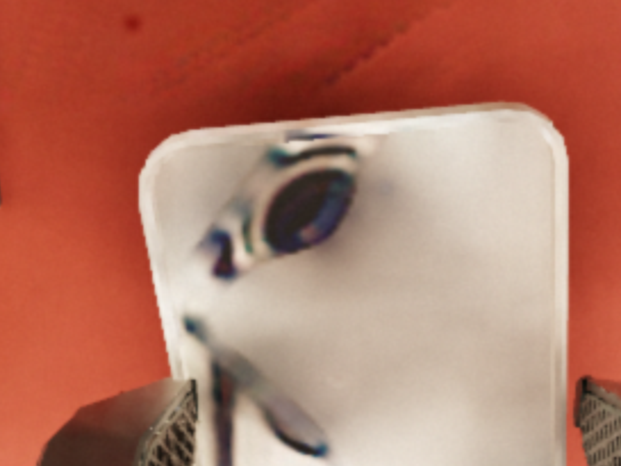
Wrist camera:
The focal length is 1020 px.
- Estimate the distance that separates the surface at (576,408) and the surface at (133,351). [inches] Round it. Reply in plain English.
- Just about 2 inches.
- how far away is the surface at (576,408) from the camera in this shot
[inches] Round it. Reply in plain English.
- Estimated at 4 inches.
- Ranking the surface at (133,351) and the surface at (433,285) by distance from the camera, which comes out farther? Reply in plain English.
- the surface at (133,351)
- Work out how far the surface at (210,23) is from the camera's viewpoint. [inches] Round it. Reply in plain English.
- Roughly 5 inches from the viewpoint.
